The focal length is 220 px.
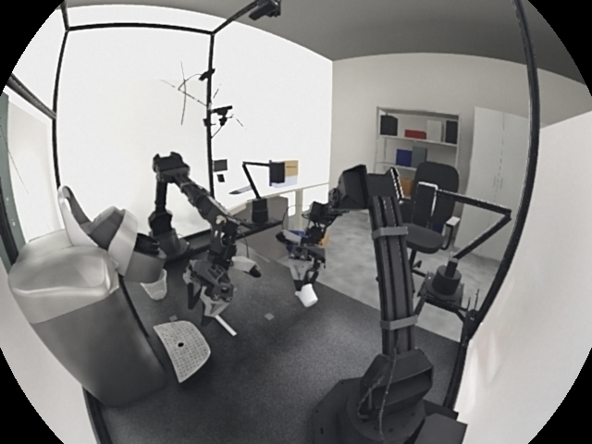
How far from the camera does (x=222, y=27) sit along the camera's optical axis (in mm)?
697

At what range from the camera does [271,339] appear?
48.7 cm

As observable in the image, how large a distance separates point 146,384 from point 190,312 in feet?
0.910

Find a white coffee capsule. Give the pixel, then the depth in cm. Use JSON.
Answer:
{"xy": [307, 299], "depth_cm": 55.1}

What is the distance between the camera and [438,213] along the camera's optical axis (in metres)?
1.747

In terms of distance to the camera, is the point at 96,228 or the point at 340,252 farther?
the point at 340,252

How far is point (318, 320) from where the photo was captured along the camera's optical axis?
21.82 inches

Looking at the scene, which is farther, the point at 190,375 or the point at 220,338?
the point at 220,338

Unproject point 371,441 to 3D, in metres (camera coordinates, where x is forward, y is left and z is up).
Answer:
(0.178, -0.100, -0.292)

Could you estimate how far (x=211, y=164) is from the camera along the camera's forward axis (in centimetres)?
99.0

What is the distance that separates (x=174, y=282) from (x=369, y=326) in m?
0.642

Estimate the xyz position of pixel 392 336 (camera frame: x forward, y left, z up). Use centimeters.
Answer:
(22.4, -11.6, -13.7)

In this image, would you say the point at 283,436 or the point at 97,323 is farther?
the point at 283,436

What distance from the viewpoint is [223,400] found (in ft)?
1.049

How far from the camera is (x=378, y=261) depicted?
265 millimetres

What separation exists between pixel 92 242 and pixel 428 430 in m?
0.590

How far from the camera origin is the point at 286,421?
11.36 inches

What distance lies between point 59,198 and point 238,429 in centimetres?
47.7
